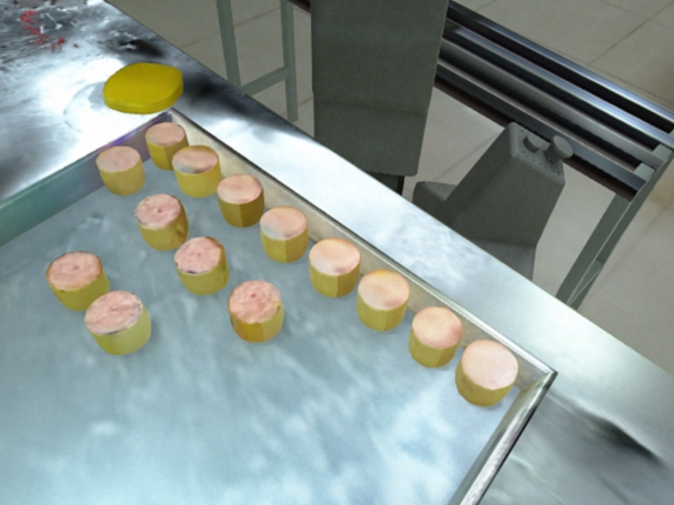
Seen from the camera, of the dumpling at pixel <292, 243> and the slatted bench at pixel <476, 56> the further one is the slatted bench.
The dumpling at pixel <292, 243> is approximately 3.7 centimetres in width.
